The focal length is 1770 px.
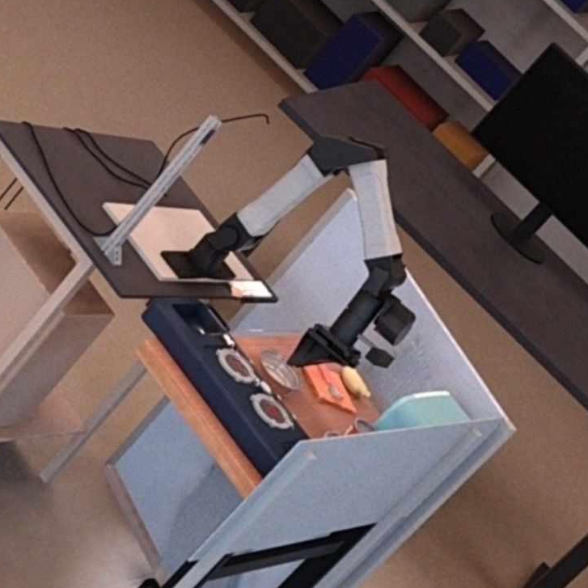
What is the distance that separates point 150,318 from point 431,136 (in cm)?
218.9

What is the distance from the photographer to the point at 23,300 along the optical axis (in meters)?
3.52

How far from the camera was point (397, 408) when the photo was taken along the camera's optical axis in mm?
3319

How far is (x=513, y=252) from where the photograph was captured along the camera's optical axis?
4.92 m

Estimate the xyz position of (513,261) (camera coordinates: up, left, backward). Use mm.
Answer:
(89, -600, -4858)

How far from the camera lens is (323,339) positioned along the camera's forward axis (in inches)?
132.00

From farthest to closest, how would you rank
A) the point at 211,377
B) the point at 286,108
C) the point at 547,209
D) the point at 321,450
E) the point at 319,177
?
the point at 547,209
the point at 286,108
the point at 319,177
the point at 211,377
the point at 321,450

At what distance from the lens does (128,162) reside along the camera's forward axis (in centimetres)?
369.7

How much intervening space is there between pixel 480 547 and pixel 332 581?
1.74m

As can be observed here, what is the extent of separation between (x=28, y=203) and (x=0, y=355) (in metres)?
1.41

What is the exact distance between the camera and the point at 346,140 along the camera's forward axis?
333.2 centimetres

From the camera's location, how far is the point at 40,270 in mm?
3535

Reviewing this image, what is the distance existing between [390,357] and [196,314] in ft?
1.23

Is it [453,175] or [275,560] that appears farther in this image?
[453,175]

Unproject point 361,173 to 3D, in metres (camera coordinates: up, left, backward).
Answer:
(0.226, -0.126, -3.318)

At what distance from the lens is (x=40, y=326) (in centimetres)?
336.8

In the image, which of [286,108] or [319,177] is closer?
[319,177]
